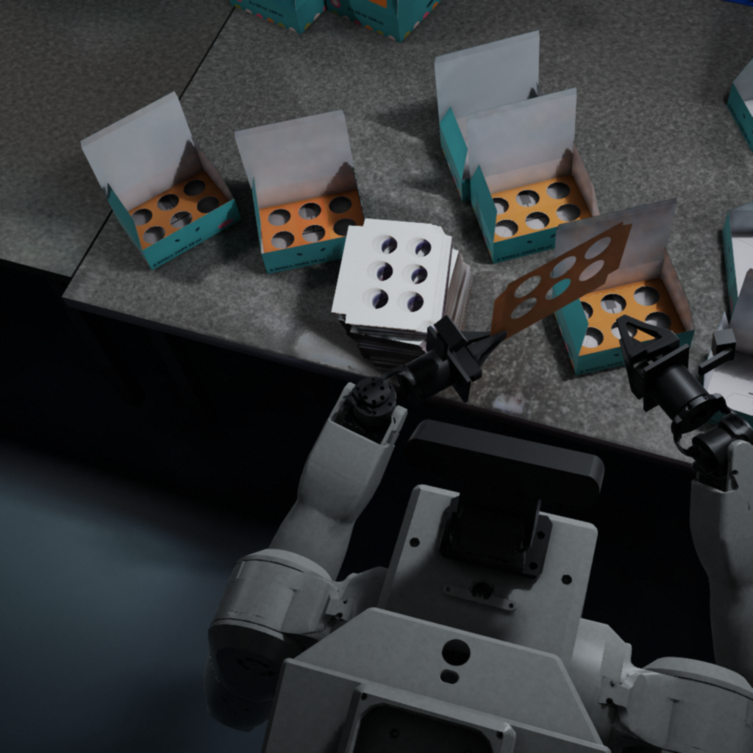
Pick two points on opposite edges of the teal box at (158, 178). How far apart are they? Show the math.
Actual size ≈ 26.3 cm
Edge pixels: (124, 116), (195, 245)
Size in pixels = √((195 - 124)² + (245 - 116)²) = 147 px
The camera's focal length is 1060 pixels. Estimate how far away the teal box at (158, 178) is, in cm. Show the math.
Depth = focal length × actual size / size in pixels = 1060 × 26.3 / 147 = 189.6 cm
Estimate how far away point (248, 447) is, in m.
2.48
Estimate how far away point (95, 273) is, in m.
1.99
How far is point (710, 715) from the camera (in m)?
0.97
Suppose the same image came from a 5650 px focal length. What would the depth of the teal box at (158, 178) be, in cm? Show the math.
Depth = focal length × actual size / size in pixels = 5650 × 26.3 / 147 = 1010.9 cm
